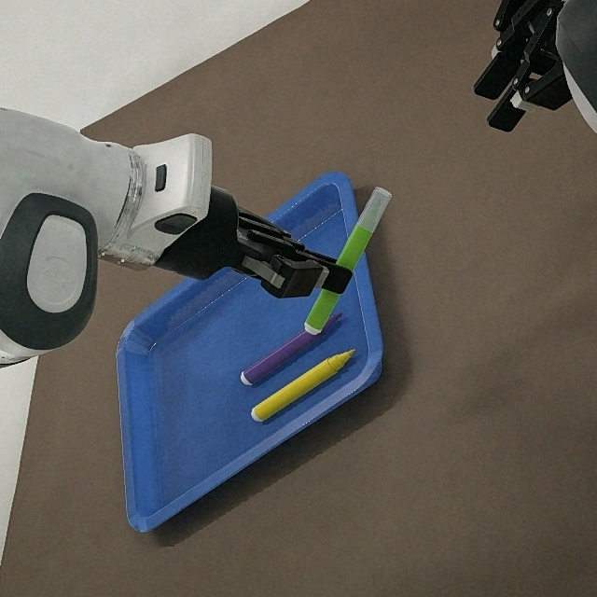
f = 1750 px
the point at [94, 290] depth from viewpoint: 4.1 ft
the purple pen at [266, 363] vs the green pen at [316, 315] farther: The purple pen
Euclidean the green pen at [316, 315]–the yellow pen at [292, 389]: 0.6 ft
the point at [474, 4] distance from the purple pen at [266, 363]: 1.3 ft
distance between the point at [94, 290] and the point at [210, 211]: 0.4 ft
depth to the yellow pen at [292, 389]: 5.3 ft
